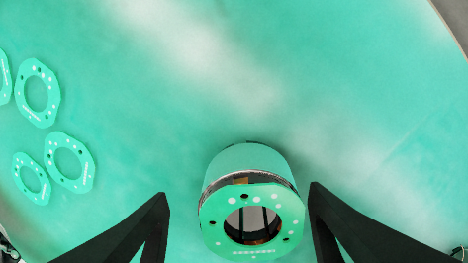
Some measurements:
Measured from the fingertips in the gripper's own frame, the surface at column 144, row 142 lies 50 mm left, 11 mm up and 28 mm forward.
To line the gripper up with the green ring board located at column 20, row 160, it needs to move 155 mm left.
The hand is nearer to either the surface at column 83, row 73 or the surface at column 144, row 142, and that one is the surface at column 144, row 142.
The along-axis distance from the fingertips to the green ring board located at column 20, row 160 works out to 24 mm.
